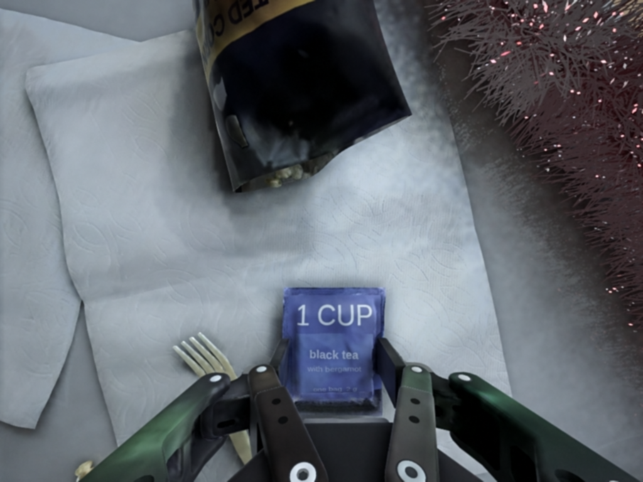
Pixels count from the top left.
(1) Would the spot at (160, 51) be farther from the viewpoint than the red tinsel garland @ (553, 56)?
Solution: Yes
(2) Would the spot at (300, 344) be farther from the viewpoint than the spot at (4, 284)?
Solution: No
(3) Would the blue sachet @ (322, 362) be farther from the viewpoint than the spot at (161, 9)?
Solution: No
